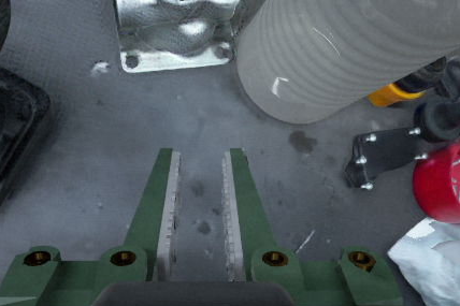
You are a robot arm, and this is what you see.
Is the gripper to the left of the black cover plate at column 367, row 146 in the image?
yes
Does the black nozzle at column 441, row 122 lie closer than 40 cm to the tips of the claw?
yes
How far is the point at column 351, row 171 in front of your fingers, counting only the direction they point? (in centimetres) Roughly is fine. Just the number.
11
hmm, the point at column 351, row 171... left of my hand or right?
right
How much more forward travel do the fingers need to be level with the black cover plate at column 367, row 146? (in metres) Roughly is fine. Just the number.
0.12
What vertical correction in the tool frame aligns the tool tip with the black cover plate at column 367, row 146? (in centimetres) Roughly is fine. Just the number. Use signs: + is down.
4
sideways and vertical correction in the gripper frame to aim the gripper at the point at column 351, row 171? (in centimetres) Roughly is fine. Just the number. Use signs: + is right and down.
10, 5
